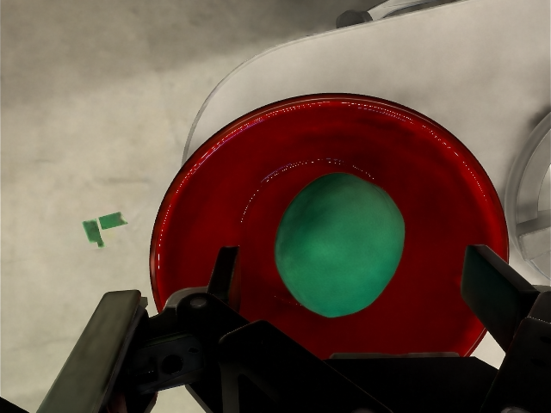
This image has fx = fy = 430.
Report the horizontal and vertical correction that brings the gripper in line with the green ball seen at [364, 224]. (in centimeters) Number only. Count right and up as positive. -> (0.8, 1.0)
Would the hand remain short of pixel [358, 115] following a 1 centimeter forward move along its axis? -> Yes.
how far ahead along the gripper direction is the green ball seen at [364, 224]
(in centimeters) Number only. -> 0.7
